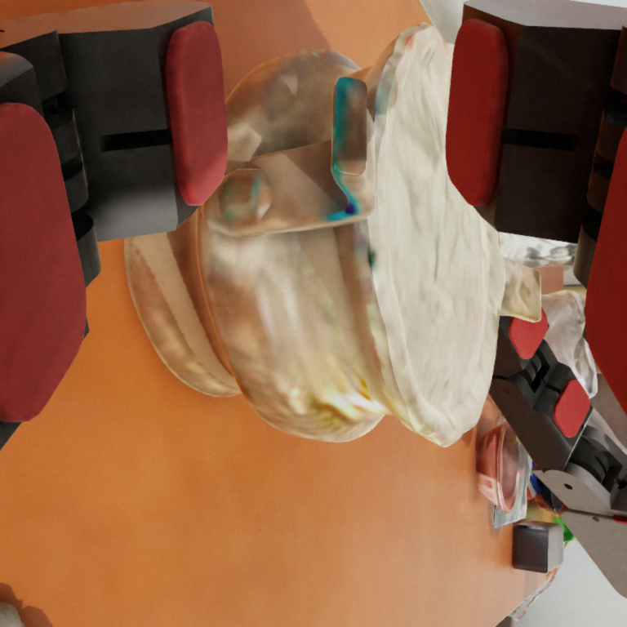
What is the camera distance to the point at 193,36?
12.8 cm

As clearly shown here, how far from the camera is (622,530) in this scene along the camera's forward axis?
17.72 inches

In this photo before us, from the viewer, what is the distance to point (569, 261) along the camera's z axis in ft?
2.40

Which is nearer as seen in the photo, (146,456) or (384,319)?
(384,319)

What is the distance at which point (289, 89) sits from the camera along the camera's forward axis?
0.775 feet

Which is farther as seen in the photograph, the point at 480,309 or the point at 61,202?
the point at 480,309

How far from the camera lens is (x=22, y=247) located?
0.250 ft

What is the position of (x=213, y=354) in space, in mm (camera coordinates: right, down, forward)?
(-41, 17, 274)

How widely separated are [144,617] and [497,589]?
62.2 centimetres

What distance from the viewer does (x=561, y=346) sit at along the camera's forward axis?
0.80 metres

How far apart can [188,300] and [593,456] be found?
321 millimetres

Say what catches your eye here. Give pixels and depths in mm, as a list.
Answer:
- small black box [544,553]: 834 mm
- reddish-brown dish [498,446]: 688 mm

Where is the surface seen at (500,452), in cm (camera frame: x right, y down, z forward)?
(19.0, 14.1, 68.2)

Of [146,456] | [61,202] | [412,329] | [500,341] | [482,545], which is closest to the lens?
[61,202]

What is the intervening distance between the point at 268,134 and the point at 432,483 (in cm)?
43.1

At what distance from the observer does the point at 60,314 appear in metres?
0.09

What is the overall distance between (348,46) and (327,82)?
0.729 ft

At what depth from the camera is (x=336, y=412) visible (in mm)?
257
